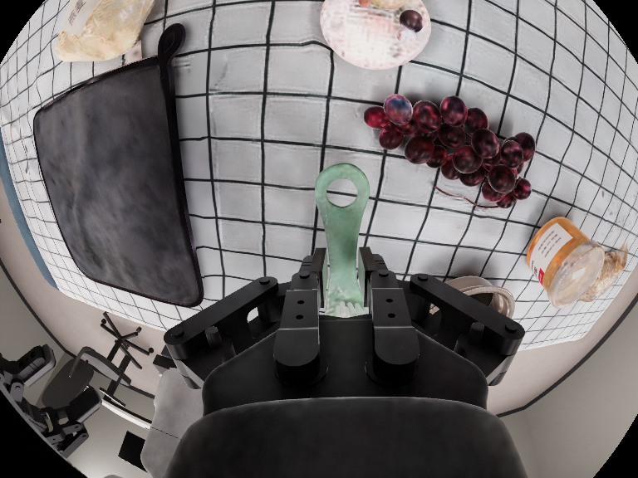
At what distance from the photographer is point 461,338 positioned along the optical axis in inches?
3.01

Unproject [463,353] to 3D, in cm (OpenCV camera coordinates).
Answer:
(5.0, 4.0, 7.1)

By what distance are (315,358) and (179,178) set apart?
20.3 centimetres

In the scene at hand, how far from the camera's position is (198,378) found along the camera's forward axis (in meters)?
0.067

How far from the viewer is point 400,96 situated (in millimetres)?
136

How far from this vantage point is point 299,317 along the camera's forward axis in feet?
0.263

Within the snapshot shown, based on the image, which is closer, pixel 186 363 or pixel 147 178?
pixel 186 363

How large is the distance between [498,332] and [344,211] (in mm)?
100

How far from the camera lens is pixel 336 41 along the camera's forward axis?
11.1cm

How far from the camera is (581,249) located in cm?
14.3

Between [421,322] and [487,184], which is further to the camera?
[487,184]

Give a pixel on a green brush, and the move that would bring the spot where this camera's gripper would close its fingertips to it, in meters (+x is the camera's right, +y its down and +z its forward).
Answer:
(342, 263), offset (0.000, -0.001, 0.006)

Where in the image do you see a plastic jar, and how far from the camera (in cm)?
(554,235), 18.0 cm

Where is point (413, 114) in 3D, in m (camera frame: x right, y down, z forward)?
(0.065, -0.085, 0.150)

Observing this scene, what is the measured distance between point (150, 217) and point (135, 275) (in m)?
0.115

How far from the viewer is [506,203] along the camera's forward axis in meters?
0.173

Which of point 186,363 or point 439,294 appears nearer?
point 186,363

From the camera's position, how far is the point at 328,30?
0.108 m

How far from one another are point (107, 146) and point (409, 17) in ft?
0.908
